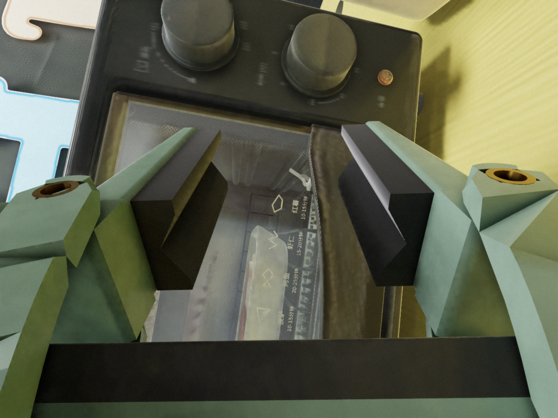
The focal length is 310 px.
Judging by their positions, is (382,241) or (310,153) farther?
(310,153)

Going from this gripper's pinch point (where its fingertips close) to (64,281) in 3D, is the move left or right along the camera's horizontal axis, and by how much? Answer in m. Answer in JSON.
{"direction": "left", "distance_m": 0.023}

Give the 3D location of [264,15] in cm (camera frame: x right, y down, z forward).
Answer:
(-0.8, -10.6, 16.7)

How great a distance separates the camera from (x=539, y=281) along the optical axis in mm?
25

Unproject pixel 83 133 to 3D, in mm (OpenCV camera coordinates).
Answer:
(-94, -36, 147)

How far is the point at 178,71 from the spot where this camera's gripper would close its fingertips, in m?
0.09

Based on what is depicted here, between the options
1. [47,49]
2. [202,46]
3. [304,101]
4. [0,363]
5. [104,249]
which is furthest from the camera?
[47,49]

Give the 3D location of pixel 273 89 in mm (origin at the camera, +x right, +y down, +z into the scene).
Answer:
(-3, -64, 163)

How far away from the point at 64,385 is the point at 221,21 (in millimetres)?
159

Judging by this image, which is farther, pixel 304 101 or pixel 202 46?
pixel 304 101

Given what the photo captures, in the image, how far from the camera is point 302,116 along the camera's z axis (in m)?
0.17

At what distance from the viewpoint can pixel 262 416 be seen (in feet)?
0.07

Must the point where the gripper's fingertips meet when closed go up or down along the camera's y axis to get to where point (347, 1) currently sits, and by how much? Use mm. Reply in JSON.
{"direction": "up", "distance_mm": 115}

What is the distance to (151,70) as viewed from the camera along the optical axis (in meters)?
0.15

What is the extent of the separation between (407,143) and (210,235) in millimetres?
55

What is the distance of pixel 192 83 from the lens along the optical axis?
157mm

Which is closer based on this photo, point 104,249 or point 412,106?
point 104,249

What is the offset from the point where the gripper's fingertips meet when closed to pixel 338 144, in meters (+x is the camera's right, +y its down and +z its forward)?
(0.031, -0.018, 0.061)

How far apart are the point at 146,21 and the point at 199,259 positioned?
147 mm

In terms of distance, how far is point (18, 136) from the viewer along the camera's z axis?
58.1 centimetres

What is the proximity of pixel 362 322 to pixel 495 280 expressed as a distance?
12.0 cm

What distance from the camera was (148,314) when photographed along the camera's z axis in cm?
6.0

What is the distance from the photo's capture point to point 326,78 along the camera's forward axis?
15.3cm

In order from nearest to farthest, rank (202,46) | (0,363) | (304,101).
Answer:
(0,363), (202,46), (304,101)

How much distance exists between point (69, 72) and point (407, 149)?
786 mm

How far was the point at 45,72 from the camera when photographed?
2.082ft

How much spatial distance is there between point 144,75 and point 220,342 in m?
0.16
